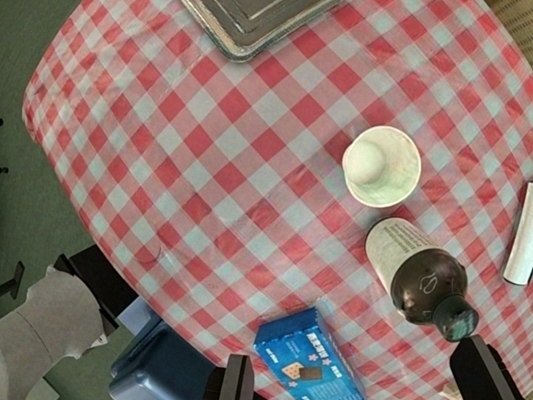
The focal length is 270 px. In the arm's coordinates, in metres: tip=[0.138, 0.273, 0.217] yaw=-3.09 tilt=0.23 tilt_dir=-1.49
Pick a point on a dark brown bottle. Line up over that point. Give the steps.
Dark brown bottle: at (418, 268)
Spot straight below the gripper: (323, 214)
Offset right in the image ≈ 0.064 m
Offset up in the image ≈ -0.007 m
Image right, in the arm's axes = (cos(yaw), sin(yaw)) = (cos(-3.09), sin(-3.09)) = (-0.999, -0.052)
Image up, in the arm's axes = (-sin(yaw), cos(yaw)) = (0.052, -0.999)
Move = offset right × image right + offset up × image up = 0.064 × (-0.999, -0.052) + (-0.007) × (0.052, -0.999) = (-0.064, 0.004) m
Target = tip + move = (0.138, 0.273) + (-0.064, 0.004) = (0.074, 0.277) m
Distance to move = √((-0.064)² + 0.004²) = 0.064 m
Lined up before the move (within 0.02 m)? 0.064 ≥ 0.02, so no
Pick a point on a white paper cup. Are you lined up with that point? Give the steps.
White paper cup: at (388, 150)
Spot straight below the gripper: (323, 214)
Offset right in the image ≈ 0.072 m
Offset up in the image ≈ 0.079 m
Image right, in the arm's axes = (cos(yaw), sin(yaw)) = (cos(-3.09), sin(-3.09)) = (-0.999, -0.052)
Image up, in the arm's axes = (-sin(yaw), cos(yaw)) = (0.052, -0.999)
Move = offset right × image right + offset up × image up = 0.072 × (-0.999, -0.052) + 0.079 × (0.052, -0.999) = (-0.068, -0.083) m
Target = tip + move = (0.138, 0.273) + (-0.068, -0.083) = (0.070, 0.190) m
Distance to move = √((-0.068)² + (-0.083)²) = 0.107 m
Lined up (within 0.02 m)? 0.107 ≥ 0.02, so no
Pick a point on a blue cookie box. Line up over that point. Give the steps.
Blue cookie box: at (311, 362)
Spot straight below the gripper: (323, 214)
Offset right in the image ≈ -0.013 m
Offset up in the image ≈ -0.196 m
Image right, in the arm's axes = (cos(yaw), sin(yaw)) = (cos(-3.09), sin(-3.09)) = (-0.999, -0.052)
Image up, in the arm's axes = (-sin(yaw), cos(yaw)) = (0.052, -0.999)
Move = offset right × image right + offset up × image up = -0.013 × (-0.999, -0.052) + (-0.196) × (0.052, -0.999) = (0.003, 0.196) m
Target = tip + move = (0.138, 0.273) + (0.003, 0.196) = (0.141, 0.469) m
Distance to move = √(0.003² + 0.196²) = 0.196 m
Lined up before the move (within 0.02 m)? 0.196 ≥ 0.02, so no
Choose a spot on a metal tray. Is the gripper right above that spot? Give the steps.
Metal tray: at (260, 18)
Spot straight below the gripper: (323, 214)
Offset right in the image ≈ -0.076 m
Offset up in the image ≈ 0.248 m
Image right, in the arm's axes = (cos(yaw), sin(yaw)) = (cos(-3.09), sin(-3.09)) = (-0.999, -0.052)
Image up, in the arm's axes = (-sin(yaw), cos(yaw)) = (0.052, -0.999)
Move = offset right × image right + offset up × image up = -0.076 × (-0.999, -0.052) + 0.248 × (0.052, -0.999) = (0.089, -0.244) m
Target = tip + move = (0.138, 0.273) + (0.089, -0.244) = (0.227, 0.029) m
Distance to move = √(0.089² + (-0.244)²) = 0.260 m
Lined up (within 0.02 m)? 0.260 ≥ 0.02, so no
